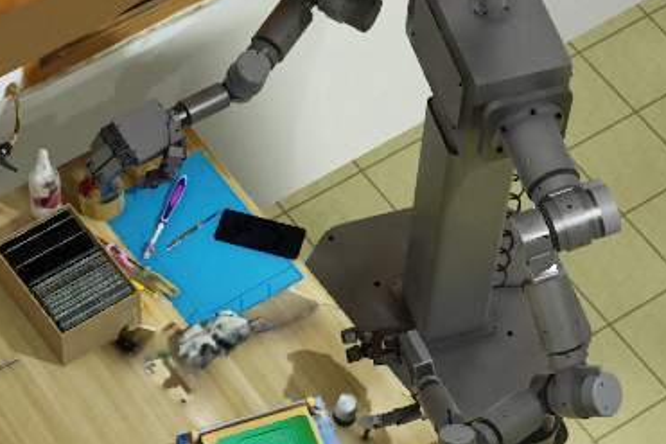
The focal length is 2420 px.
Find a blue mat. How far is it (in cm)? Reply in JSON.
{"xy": [218, 277], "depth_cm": 446.6}
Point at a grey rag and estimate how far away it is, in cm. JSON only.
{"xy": [207, 342], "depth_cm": 433.9}
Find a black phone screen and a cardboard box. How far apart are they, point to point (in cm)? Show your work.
Black phone screen: pixel (257, 230), depth ≈ 452.0 cm
Cardboard box: pixel (87, 333), depth ≈ 431.4 cm
Difference in the image plane ≈ 35.4 cm
Depth difference = 452.0 - 431.4 = 20.6 cm
Distance = sqrt(difference in the image plane^2 + depth difference^2) = sqrt(35.4^2 + 20.6^2) = 41.0 cm
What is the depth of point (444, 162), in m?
4.39
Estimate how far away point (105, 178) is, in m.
4.44
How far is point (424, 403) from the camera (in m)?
4.00
